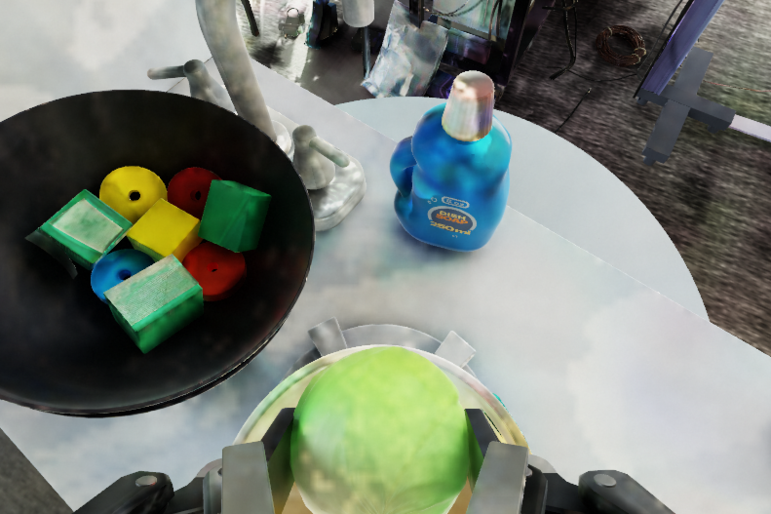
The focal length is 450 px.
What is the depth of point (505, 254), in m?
0.306
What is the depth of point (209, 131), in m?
0.269
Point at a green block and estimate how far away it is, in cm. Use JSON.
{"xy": [219, 222], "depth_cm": 26.0}
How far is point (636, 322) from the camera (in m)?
0.283
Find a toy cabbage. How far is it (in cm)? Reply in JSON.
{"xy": [385, 411], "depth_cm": 12.9}
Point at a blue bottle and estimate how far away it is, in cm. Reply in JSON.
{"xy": [435, 195], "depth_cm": 25.0}
